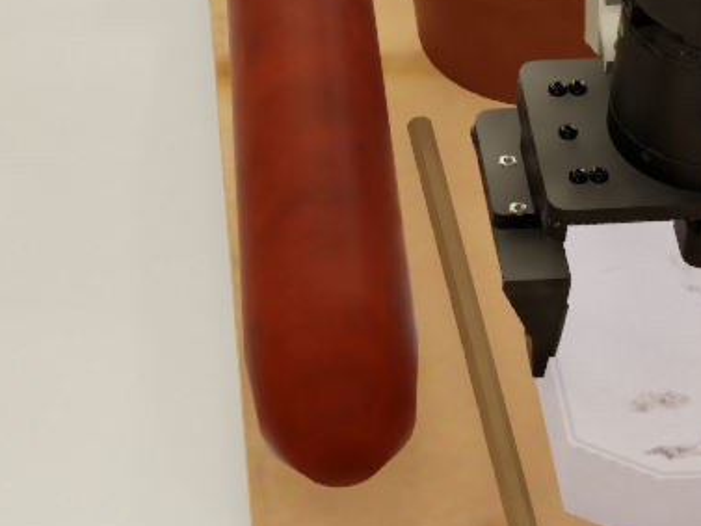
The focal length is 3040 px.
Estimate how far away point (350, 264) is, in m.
0.942
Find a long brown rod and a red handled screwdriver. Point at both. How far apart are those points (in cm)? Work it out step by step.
Long brown rod: at (484, 389), depth ≈ 96.6 cm
Red handled screwdriver: at (322, 259), depth ≈ 94.3 cm
Difference across the image ≈ 6.5 cm
Depth difference = 96.6 - 94.3 = 2.3 cm
Distance = √(difference across the image² + depth difference²) = √(6.5² + 2.3²) = 6.9 cm
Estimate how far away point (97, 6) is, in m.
1.145
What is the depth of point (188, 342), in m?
1.009
